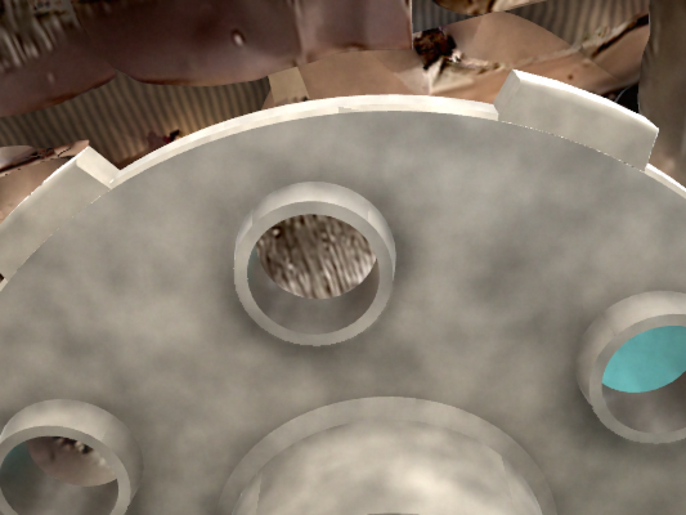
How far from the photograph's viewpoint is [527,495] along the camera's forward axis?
0.109 metres

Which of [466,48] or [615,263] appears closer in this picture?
[615,263]

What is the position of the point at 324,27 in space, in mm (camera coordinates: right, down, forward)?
(-10, -133, 508)

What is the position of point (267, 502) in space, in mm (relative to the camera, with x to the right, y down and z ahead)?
(-9, 29, 103)

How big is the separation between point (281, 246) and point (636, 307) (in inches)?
21.86

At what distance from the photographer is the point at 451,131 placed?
0.096 meters

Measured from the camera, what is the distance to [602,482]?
0.376 ft

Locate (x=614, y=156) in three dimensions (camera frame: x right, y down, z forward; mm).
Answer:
(30, -11, 97)

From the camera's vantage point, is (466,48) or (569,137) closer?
(569,137)

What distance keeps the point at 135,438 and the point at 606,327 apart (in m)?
0.060

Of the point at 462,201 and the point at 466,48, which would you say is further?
the point at 466,48

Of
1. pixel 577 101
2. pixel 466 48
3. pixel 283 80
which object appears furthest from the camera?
pixel 466 48

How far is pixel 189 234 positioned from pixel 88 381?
0.080ft

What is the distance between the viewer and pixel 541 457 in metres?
0.113

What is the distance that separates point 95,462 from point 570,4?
1.589 ft

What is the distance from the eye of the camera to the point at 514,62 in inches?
25.77

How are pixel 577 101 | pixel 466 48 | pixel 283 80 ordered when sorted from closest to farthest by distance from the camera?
pixel 577 101 → pixel 283 80 → pixel 466 48

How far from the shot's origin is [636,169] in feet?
0.319

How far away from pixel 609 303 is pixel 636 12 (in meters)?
0.570

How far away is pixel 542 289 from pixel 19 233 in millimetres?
61

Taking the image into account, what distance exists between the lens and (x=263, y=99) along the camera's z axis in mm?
630

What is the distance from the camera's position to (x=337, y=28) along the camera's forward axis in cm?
51.1

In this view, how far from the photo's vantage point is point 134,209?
10.0cm
